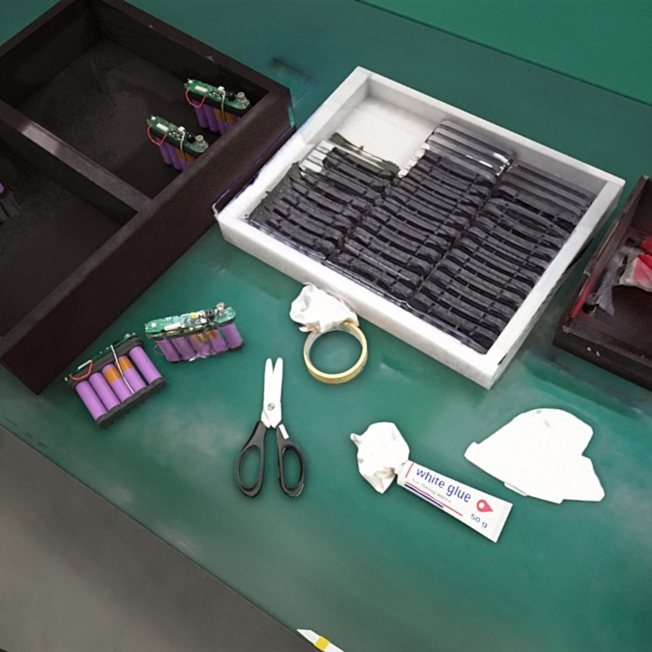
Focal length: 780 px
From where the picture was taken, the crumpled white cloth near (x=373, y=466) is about 37.8 inches away.
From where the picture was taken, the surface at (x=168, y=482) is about 39.3 inches away.
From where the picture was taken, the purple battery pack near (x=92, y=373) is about 41.8 inches away.
